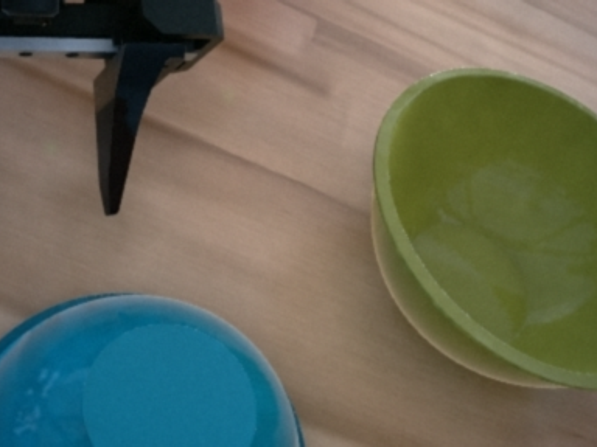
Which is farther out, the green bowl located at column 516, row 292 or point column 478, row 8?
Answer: Point column 478, row 8.
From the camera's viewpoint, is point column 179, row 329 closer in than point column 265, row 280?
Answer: Yes.
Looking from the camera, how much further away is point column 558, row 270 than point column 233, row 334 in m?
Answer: 0.140 meters.
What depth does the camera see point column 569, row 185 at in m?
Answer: 0.507 meters.
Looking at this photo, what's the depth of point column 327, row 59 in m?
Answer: 0.554 meters.
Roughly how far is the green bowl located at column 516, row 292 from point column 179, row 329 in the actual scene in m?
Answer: 0.235 meters.
